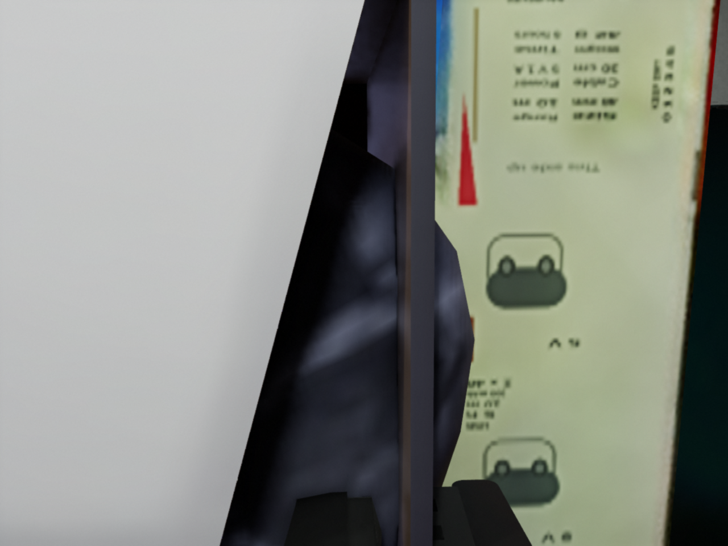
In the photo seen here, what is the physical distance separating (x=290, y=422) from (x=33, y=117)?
2.8 centimetres

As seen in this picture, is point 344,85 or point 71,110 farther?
point 344,85

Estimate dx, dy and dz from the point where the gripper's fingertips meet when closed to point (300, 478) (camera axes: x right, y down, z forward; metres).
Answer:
(-0.008, -0.009, -0.004)

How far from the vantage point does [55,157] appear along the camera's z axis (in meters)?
0.044

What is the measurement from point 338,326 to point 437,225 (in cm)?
1.2

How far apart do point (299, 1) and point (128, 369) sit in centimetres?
2.4

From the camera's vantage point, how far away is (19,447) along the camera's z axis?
4.7 centimetres

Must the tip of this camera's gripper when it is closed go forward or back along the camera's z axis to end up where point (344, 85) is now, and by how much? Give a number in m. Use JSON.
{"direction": "forward", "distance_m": 0.095}

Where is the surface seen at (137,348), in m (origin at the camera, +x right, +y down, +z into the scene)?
(-0.014, 0.005, 0.046)

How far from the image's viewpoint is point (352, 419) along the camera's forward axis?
0.059m

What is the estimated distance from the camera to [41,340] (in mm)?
46

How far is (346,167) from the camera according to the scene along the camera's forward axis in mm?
59

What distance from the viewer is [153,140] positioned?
0.043 meters

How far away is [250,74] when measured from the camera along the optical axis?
4.3cm

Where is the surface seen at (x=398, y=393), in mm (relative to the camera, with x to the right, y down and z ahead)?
(3, 9, 60)

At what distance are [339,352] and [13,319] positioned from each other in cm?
2.3

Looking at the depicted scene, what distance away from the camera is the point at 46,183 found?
1.73 inches

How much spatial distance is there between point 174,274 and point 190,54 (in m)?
0.013

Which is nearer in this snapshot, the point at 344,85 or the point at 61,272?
the point at 61,272

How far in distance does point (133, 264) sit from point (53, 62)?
12mm

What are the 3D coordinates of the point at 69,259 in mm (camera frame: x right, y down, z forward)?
(-17, -1, 45)

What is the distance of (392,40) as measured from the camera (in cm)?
6.2

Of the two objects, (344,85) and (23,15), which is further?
(344,85)

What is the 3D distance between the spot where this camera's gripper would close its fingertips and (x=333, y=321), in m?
0.022
